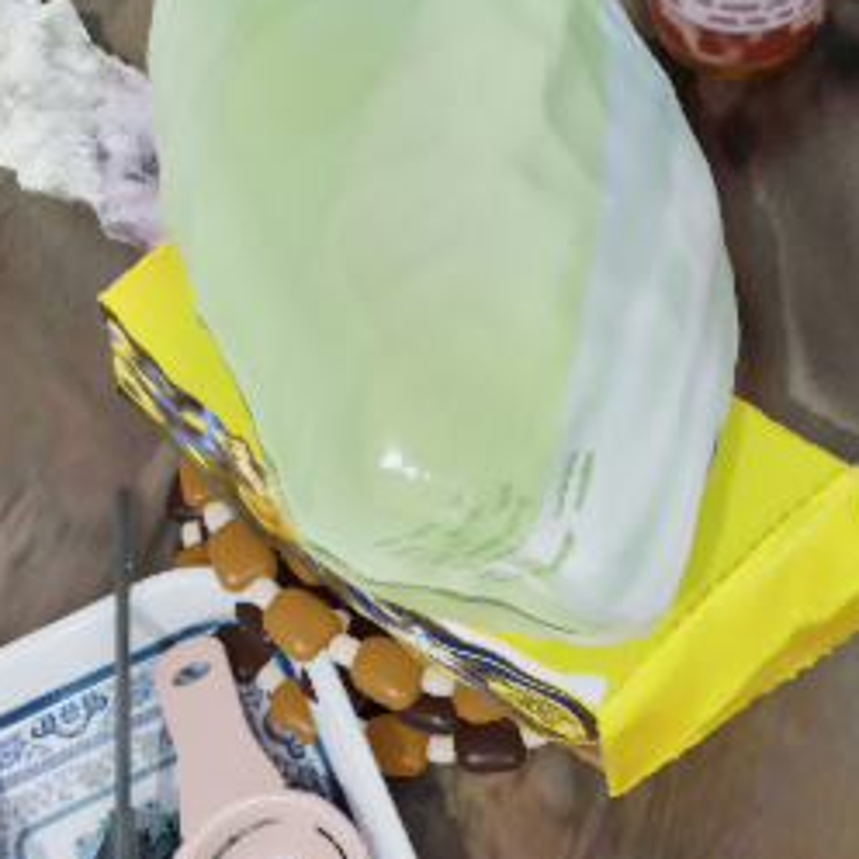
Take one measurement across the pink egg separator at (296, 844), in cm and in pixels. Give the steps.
Physical size: about 5.0 cm
Edge pixels: (176, 848), (362, 843)
Size in the image = sqrt((362 - 176)^2 + (848 - 843)^2) = 186 px
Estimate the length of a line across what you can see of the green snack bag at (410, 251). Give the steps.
Physical size: about 11.9 cm
Edge pixels: (177, 251), (726, 251)
Size in the image = 726 - 177 = 549 px
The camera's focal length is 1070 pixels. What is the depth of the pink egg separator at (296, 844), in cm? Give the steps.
Distance = focal length * physical size / size in the image = 1070 * 5.0 / 186 = 28.8 cm
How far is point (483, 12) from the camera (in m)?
0.22
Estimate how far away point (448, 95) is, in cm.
20.7
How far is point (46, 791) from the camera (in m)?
0.31
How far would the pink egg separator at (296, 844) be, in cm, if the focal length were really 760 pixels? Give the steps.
Distance = focal length * physical size / size in the image = 760 * 5.0 / 186 = 20.4 cm
